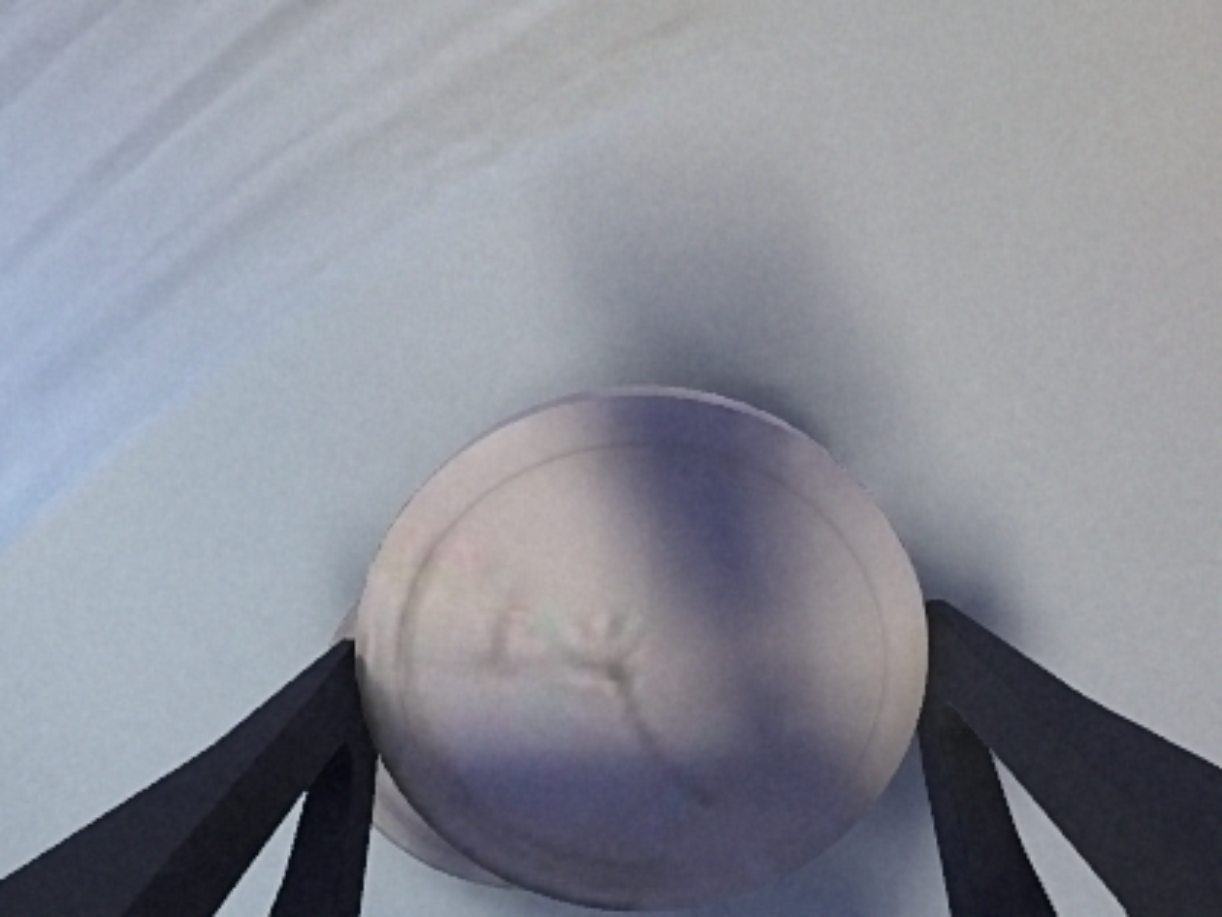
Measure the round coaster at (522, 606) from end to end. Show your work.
Physical size ≈ 7.7 cm
Opposite edges: (355, 647), (927, 647)
Size in the image = 927 - 355 = 572 px
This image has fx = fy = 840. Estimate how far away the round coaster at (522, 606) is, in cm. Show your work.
Depth = focal length * physical size / size in the image = 840 * 7.7 / 572 = 11.3 cm
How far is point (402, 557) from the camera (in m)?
0.105
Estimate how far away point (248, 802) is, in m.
0.076
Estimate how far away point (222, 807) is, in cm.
7.1
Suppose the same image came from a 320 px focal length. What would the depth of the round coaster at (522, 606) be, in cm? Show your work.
Depth = focal length * physical size / size in the image = 320 * 7.7 / 572 = 4.3 cm
